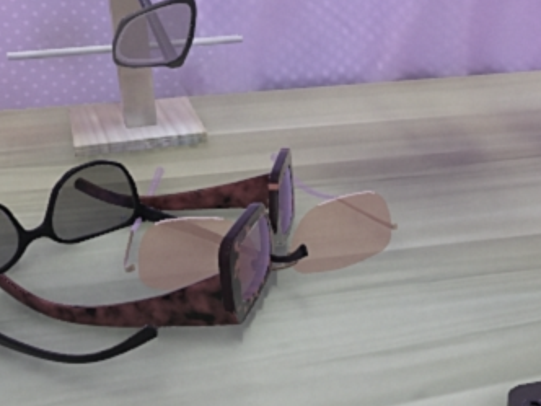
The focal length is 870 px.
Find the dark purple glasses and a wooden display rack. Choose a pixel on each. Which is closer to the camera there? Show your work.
Dark purple glasses: at (142, 39), depth ~ 43.4 cm
Wooden display rack: at (92, 137), depth ~ 62.9 cm
Depths: 43.4 < 62.9
Answer: dark purple glasses
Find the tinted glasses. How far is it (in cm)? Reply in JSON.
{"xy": [343, 245], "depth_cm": 45.4}
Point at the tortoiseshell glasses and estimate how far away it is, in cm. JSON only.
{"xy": [204, 305], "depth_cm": 39.1}
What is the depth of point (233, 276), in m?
0.39
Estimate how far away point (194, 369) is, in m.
0.38
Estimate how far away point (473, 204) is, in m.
0.54
